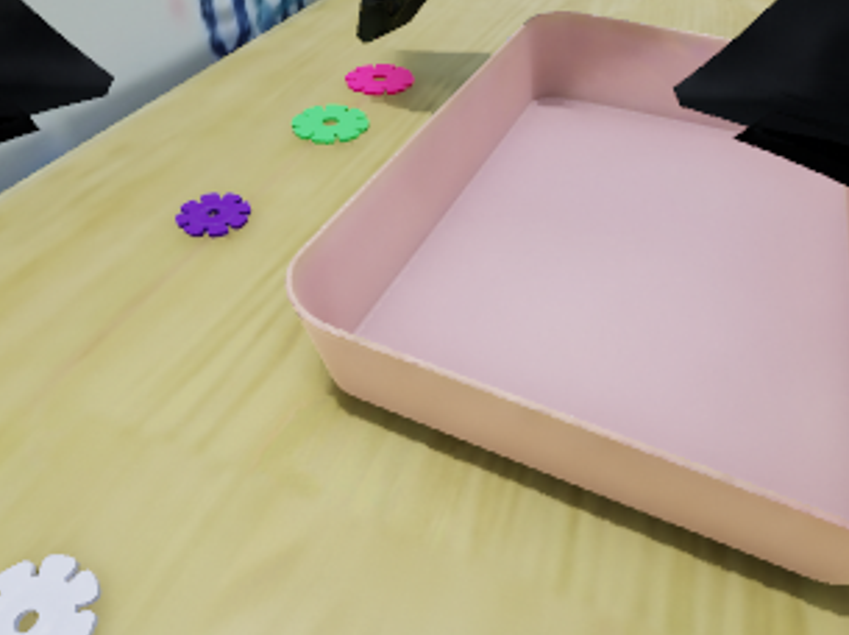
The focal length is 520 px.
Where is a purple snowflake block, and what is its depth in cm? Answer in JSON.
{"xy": [199, 218], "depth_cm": 22.7}
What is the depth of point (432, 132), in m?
0.20
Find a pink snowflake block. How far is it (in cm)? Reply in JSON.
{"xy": [393, 76], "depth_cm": 32.1}
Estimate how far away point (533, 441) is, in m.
0.14
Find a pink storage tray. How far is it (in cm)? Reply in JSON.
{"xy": [546, 207], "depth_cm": 23.4}
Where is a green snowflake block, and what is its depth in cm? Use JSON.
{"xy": [354, 118], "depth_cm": 28.6}
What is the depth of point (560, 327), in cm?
18.7
